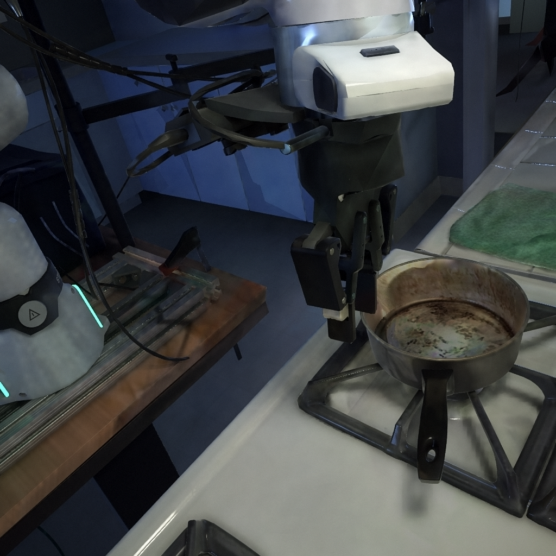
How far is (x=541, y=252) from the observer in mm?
663

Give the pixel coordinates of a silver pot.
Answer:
(417,326)

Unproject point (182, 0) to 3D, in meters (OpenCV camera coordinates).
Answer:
(-0.055, -0.160, 0.300)

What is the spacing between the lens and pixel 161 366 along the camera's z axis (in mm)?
728

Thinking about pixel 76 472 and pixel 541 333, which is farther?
pixel 76 472

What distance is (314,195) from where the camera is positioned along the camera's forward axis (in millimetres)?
354

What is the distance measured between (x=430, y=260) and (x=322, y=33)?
0.339 m

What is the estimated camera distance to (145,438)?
29.67 inches

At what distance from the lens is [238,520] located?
0.457 meters

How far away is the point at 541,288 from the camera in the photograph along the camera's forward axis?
0.624 metres

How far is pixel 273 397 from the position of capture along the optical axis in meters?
0.561

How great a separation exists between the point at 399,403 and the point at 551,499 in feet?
0.607

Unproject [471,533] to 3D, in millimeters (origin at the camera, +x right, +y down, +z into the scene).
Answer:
(153, 203, 412)

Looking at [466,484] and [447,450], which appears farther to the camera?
[447,450]

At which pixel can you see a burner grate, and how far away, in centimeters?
(529, 469), 43.8 centimeters

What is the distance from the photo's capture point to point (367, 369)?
534mm

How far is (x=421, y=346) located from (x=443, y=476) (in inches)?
5.47

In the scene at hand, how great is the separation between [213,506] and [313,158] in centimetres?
32.5

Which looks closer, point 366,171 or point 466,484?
point 366,171

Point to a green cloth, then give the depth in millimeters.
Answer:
(504, 220), 731 millimeters
